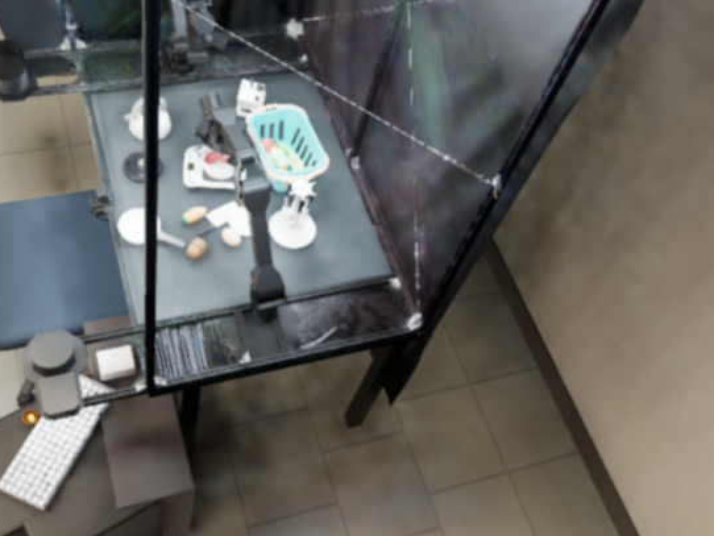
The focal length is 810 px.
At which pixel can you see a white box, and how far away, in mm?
(112,360), 2248 mm

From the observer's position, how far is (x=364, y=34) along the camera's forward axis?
229.7 centimetres

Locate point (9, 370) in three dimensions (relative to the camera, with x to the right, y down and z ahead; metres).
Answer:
(-1.192, 0.353, 2.738)

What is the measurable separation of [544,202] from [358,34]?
1013 mm

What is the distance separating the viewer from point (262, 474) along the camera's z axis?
273.9 cm

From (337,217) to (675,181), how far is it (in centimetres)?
95.9

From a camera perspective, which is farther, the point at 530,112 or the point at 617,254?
the point at 617,254

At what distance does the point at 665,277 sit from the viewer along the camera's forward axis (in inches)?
96.65

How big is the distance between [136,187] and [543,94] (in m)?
1.28

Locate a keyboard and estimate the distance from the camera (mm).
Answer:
(46, 447), 2115 mm

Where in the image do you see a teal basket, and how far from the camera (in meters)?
(294, 112), 2.440 meters

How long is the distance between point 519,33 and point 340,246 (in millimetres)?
936

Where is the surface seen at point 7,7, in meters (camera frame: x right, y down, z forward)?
(-1.065, -0.795, 2.410)

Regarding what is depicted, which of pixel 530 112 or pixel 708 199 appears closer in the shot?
pixel 530 112

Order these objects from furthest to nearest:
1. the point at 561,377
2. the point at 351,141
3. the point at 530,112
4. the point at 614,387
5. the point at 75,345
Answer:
the point at 561,377, the point at 614,387, the point at 351,141, the point at 75,345, the point at 530,112

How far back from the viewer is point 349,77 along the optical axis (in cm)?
245.5

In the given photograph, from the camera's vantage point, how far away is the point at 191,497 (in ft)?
7.23

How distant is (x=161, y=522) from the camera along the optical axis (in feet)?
7.61

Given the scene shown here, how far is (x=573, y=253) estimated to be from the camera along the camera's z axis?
285.6cm

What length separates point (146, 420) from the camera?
2.23m
